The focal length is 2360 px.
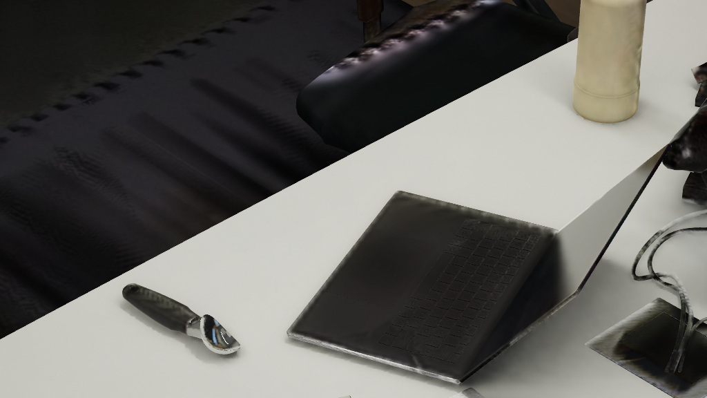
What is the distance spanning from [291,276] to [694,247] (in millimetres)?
523

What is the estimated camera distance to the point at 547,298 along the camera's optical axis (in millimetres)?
2756

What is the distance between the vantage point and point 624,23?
321.3 cm

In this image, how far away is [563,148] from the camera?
10.650 feet

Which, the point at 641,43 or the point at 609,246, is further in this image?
the point at 641,43

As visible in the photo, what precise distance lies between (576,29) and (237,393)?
1121 mm

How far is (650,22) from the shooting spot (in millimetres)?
3537

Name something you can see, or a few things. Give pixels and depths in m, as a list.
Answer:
- black laptop (441, 299): 2.928 m
- cream bottle (616, 24): 3.211 m
- ice cream scoop (183, 314): 2.879 m

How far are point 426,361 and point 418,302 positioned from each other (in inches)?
4.62

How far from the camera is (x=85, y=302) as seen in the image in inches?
115.74

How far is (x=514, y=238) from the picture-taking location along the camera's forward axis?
3.04m

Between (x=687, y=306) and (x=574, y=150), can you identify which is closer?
(x=687, y=306)

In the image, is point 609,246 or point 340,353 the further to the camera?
point 609,246

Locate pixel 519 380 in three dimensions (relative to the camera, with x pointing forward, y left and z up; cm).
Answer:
(282.0, -19.8, -21.6)

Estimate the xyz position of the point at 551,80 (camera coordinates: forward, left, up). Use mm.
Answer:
(3395, -285, 170)

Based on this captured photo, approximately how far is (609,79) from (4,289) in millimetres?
1415

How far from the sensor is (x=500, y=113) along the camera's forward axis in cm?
331.9

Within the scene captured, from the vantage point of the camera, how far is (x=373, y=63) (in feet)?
13.11
